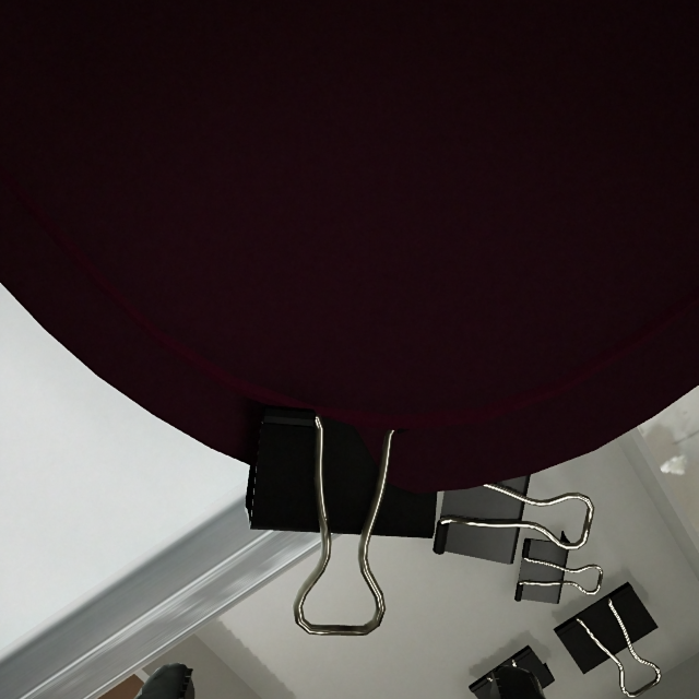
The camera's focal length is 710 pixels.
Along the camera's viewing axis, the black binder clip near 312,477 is 7.1 cm out.
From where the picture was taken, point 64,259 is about 7.0 cm away.
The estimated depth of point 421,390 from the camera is 7.2 cm.
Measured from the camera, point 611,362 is 7.1 cm away.
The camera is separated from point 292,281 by 7.1 cm.
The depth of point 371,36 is 6.9 cm.
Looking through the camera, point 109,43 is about 6.9 cm away.
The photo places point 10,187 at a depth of 6.8 cm.
